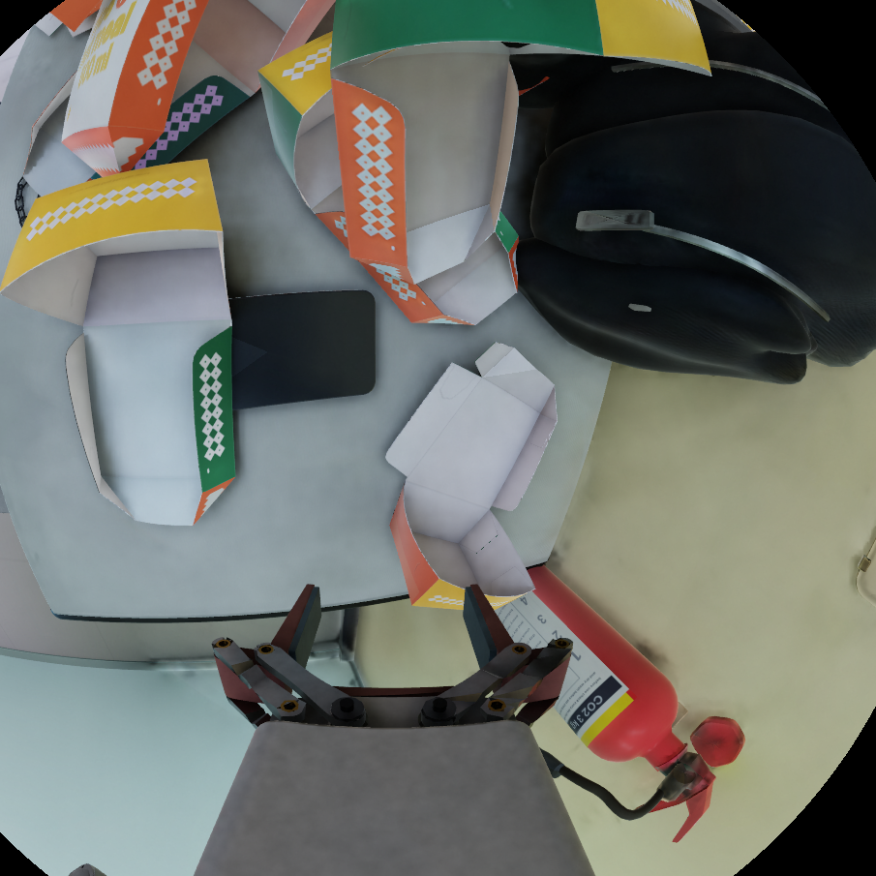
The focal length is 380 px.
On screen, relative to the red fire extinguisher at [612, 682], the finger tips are higher.
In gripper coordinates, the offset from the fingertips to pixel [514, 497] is 115 mm to the right, 20 mm up and 137 mm forward.
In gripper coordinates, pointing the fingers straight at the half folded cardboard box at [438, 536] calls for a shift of 45 mm to the right and 23 mm down.
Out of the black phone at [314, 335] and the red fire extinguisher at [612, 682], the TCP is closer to the black phone.
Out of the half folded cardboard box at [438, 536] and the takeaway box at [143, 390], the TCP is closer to the half folded cardboard box.
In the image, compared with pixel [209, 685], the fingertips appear higher.
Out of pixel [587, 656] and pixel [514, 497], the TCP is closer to pixel [514, 497].
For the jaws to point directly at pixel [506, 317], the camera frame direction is up.
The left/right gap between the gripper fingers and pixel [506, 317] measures 96 mm to the right.
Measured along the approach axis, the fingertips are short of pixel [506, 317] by 108 mm.
